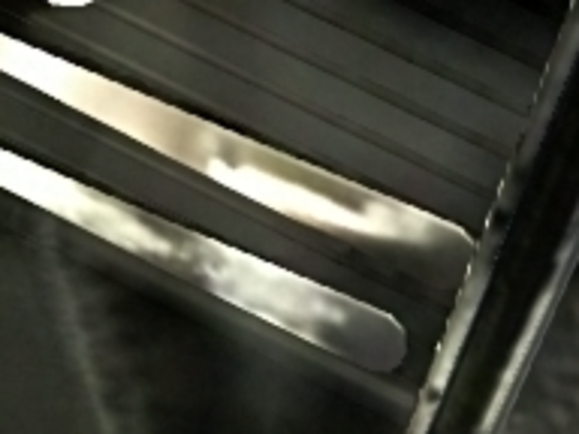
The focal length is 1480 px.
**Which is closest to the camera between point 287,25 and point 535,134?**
Point 535,134.

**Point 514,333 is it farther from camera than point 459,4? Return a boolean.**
False

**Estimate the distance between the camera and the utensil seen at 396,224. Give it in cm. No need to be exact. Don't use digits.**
Twenty-three centimetres.

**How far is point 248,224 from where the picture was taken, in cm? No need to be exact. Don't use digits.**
Twenty-five centimetres.

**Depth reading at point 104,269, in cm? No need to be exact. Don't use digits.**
Twenty-six centimetres.

